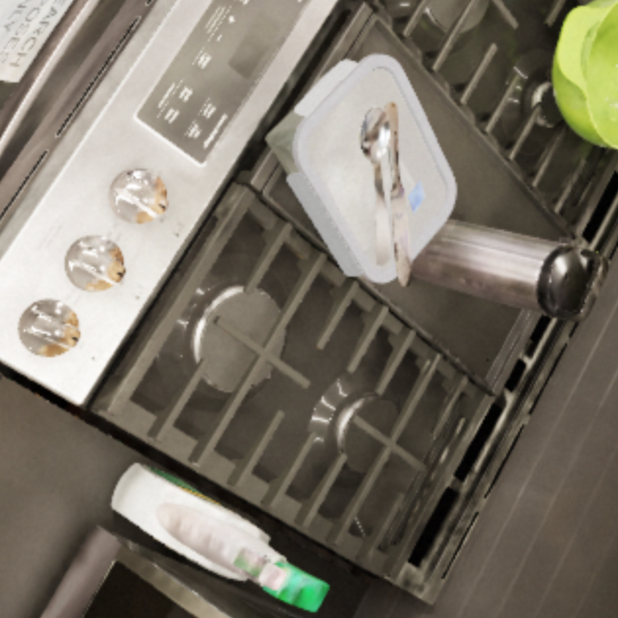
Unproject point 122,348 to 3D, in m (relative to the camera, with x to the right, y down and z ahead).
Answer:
(-0.175, 0.036, 1.079)

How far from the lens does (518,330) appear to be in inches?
55.00

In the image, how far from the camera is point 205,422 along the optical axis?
121.2 centimetres

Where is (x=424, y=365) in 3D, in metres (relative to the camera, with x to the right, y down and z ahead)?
(0.137, 0.067, 1.320)

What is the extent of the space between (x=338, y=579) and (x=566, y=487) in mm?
311

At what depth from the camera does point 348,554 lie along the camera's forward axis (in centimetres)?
131.5

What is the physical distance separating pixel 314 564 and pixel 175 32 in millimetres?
683

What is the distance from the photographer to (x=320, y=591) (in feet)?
3.382

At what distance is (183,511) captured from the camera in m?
1.110

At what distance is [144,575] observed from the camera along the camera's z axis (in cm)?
107.9

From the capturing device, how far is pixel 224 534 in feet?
3.601

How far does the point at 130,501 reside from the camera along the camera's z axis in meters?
1.154

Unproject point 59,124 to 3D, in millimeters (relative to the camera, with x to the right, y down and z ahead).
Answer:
(-256, -190, 1170)

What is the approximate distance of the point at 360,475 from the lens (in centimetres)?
135.7
